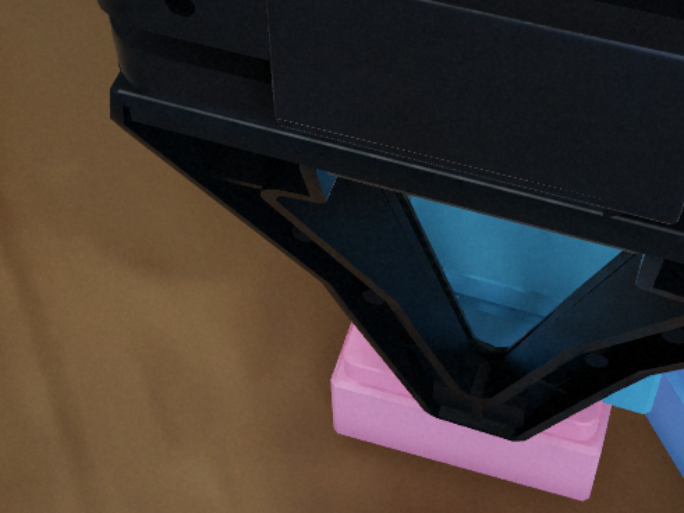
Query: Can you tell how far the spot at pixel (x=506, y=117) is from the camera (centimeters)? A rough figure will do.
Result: 10
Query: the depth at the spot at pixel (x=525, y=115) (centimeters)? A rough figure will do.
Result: 10
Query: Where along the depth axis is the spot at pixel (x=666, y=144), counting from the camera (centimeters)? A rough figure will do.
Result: 10
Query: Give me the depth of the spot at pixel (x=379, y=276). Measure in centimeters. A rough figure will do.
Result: 15
